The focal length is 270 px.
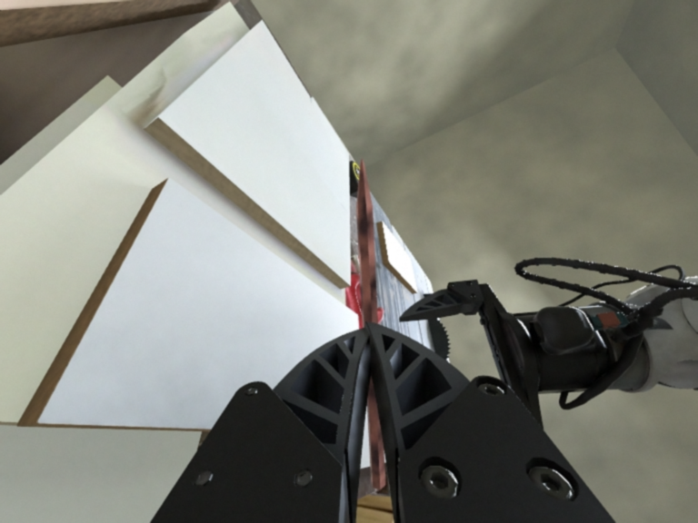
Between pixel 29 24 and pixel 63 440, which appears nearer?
pixel 63 440

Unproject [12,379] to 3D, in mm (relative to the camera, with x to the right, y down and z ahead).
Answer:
(-119, 42, 96)

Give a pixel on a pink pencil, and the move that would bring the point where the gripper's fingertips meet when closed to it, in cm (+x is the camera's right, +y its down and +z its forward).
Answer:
[366, 219], offset (-0.2, -5.0, -1.1)

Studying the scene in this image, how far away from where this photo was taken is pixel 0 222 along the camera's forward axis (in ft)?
0.342

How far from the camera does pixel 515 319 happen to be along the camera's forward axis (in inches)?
10.11

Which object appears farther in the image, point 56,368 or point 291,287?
point 291,287

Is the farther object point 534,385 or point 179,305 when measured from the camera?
point 534,385

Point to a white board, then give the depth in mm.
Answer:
(394, 264), 675 mm

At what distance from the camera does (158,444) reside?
14.2 cm

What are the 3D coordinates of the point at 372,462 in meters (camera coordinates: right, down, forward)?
(0.011, 0.093, 0.125)

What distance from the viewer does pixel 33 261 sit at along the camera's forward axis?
4.29 inches

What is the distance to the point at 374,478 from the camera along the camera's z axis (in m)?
0.126

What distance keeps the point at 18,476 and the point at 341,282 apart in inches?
10.25

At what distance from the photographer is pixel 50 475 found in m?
0.108

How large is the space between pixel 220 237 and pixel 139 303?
0.211ft

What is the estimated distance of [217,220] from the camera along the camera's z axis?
178mm

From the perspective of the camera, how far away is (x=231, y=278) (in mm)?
174

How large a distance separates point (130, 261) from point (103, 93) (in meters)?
0.127

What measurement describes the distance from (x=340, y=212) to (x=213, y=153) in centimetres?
20.3
